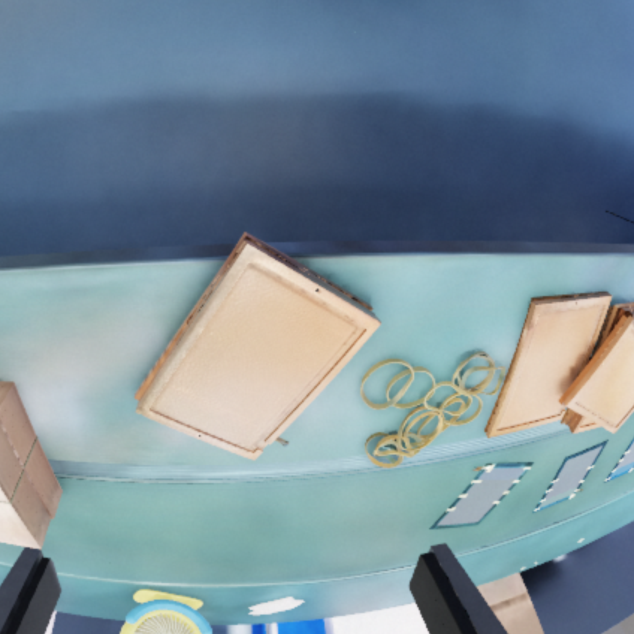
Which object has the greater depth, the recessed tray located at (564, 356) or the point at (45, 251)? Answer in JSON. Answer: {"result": "point at (45, 251)"}
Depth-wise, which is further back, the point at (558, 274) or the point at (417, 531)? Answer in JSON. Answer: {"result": "point at (417, 531)"}
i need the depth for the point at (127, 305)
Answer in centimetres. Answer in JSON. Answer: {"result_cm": 43.4}
